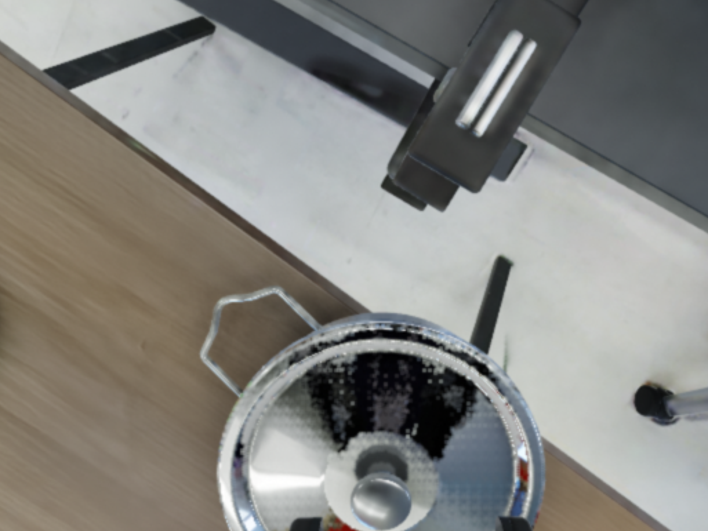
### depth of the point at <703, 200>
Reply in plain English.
0.123 m.

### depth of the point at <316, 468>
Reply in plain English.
0.144 m.

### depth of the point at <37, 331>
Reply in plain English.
0.179 m.

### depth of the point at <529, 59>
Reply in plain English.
0.077 m.

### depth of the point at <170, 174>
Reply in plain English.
0.169 m.

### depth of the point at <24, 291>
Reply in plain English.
0.176 m.

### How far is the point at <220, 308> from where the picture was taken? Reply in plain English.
Approximately 0.146 m.

